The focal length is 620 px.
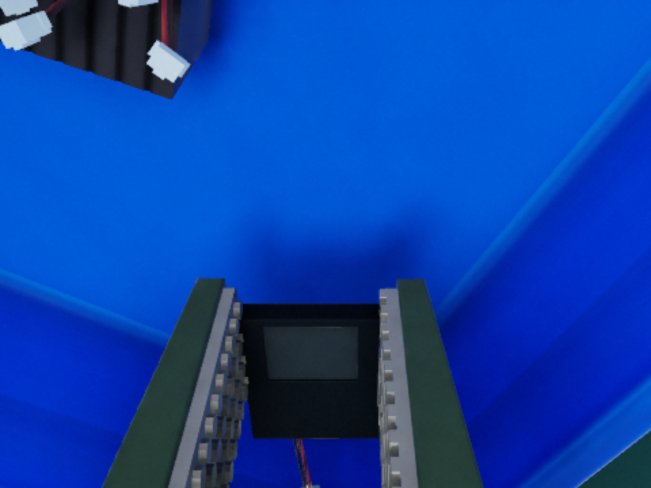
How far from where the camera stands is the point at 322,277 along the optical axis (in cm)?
15.7

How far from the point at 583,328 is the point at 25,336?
0.133m

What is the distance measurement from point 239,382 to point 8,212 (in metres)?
0.081

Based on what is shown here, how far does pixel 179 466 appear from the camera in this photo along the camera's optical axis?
76 millimetres

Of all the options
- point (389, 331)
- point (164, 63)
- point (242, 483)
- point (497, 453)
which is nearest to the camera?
point (164, 63)

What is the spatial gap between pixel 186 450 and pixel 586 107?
105 mm

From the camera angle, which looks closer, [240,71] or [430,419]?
[430,419]

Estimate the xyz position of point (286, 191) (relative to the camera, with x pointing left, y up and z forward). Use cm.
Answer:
(0.9, 1.2, 14.3)

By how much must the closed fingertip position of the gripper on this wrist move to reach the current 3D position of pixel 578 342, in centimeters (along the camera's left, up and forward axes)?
(-5.6, -0.4, 2.1)

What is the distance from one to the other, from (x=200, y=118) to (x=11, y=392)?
80 millimetres

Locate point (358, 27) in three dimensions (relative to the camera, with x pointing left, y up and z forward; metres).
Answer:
(-0.007, 0.043, 0.122)

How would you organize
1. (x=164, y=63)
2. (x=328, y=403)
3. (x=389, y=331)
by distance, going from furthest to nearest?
(x=328, y=403), (x=389, y=331), (x=164, y=63)

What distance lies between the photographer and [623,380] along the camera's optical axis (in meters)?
0.121

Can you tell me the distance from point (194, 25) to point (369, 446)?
4.78 inches

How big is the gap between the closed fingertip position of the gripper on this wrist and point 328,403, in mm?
14

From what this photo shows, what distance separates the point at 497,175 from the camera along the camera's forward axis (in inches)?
5.49

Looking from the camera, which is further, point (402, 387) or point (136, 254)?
point (136, 254)

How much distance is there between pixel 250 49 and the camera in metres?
0.125

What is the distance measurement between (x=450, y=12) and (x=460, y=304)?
0.073 m

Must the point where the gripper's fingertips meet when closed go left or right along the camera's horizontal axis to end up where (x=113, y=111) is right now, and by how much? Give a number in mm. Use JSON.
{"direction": "left", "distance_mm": 43}

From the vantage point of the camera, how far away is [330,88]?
5.08 inches

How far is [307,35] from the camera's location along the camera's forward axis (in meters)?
0.123

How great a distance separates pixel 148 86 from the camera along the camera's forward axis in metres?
0.098

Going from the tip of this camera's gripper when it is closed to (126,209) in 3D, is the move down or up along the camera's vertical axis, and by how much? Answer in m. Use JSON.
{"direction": "up", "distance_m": 0.025}

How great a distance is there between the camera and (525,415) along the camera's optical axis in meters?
0.138

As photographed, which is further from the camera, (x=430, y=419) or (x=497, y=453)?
(x=497, y=453)

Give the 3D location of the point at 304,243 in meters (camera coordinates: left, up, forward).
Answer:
(0.005, 0.000, 0.151)
